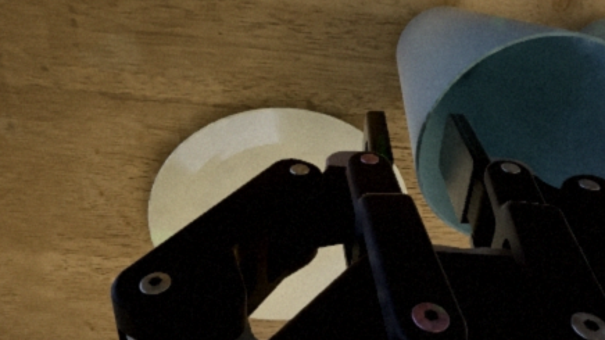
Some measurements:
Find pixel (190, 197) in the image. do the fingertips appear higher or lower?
higher
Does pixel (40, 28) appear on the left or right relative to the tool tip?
left
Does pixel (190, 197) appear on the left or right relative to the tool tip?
left
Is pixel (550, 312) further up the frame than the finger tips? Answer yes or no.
no
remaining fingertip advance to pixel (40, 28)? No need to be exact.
about 4 in
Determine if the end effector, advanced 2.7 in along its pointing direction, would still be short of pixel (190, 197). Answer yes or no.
yes
